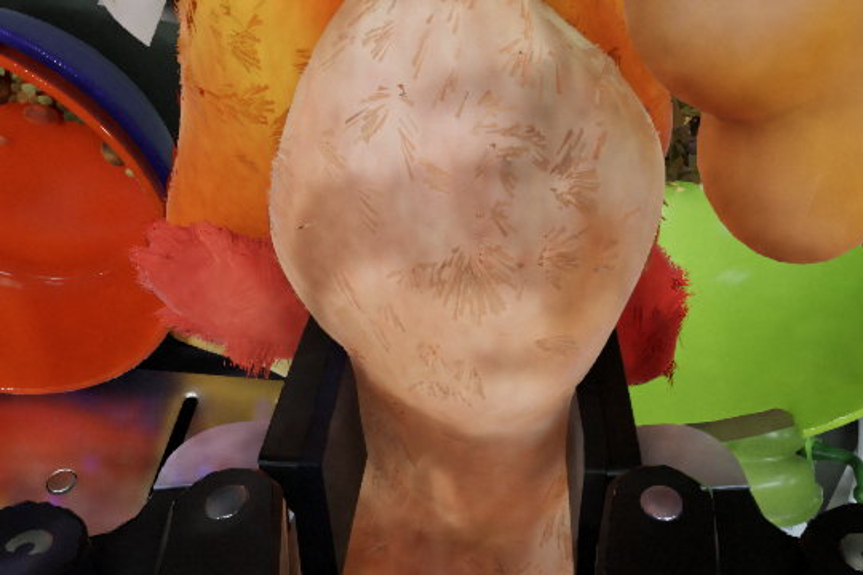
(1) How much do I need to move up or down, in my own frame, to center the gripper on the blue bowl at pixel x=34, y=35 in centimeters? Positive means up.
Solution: +1.6
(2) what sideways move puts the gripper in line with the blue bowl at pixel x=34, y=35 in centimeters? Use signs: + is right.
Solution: -13.0
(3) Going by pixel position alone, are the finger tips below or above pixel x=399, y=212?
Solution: below
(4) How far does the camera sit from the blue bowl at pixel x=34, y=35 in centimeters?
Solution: 23.2
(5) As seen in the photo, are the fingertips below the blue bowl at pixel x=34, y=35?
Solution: yes
